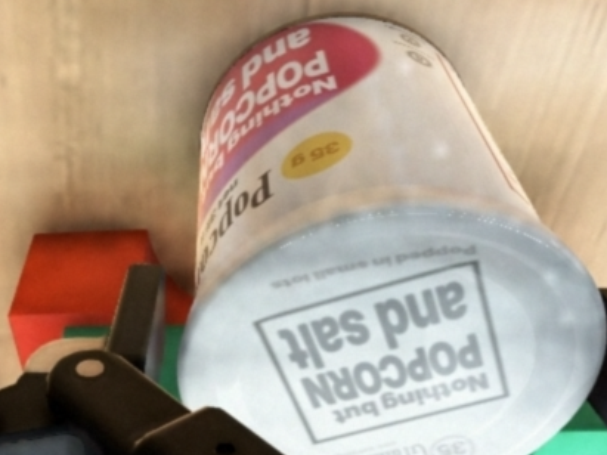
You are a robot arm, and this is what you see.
(1) How far is the surface at 173,39 from where the picture was taken (cm)? Answer in JSON.
Solution: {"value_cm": 19.4}
(2) The surface at 550,313 is how far from the camera (cm)? Answer in JSON.
Solution: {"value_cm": 13.9}
(3) How far apart, point to point, are the surface at 581,92 and the surface at 492,241 (cm)? Answer in JSON.
Solution: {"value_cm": 10.6}
(4) Could you estimate how far the surface at 58,198 is from the camera (cm)? Answer in JSON.
Solution: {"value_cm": 21.9}
(5) Measure how far the surface at 384,179 and the surface at 173,39 are from each other. In cm, please. Answer in JSON.
Solution: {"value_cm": 8.8}
(6) I'd like the distance from the camera to the surface at 581,92. In cm, please. Answer in JSON.
Solution: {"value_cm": 21.5}
